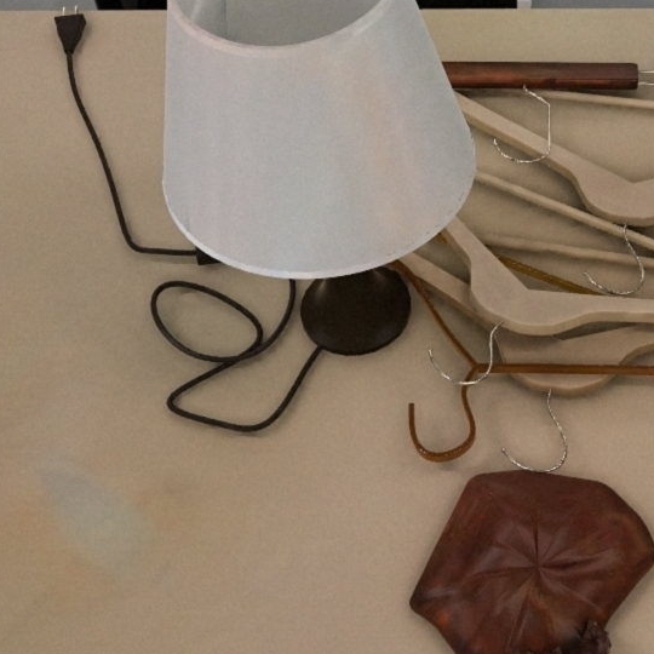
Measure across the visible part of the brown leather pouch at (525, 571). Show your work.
True size ≈ 13.5 cm
Edge pixels: (443, 530), (611, 615)
Size in the image = √((611 − 443)² + (615 − 530)²) = 188 px
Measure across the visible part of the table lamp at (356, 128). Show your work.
True size ≈ 20.3 cm
Edge pixels: (164, 123), (469, 131)
Size in the image = √((469 − 164)² + (131 − 123)²) = 305 px
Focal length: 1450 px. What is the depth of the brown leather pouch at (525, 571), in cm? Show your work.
Distance from the camera = focal length × true size / size in the image = 1450 × 13.5 / 188 = 104.1 cm
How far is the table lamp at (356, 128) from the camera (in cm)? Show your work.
Distance from the camera = focal length × true size / size in the image = 1450 × 20.3 / 305 = 96.5 cm
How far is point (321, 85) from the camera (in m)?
0.871
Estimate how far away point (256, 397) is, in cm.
114.0
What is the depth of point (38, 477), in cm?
110.2
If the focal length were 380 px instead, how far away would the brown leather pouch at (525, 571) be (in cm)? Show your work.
Distance from the camera = focal length × true size / size in the image = 380 × 13.5 / 188 = 27.3 cm
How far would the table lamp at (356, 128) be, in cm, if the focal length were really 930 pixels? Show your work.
Distance from the camera = focal length × true size / size in the image = 930 × 20.3 / 305 = 61.9 cm
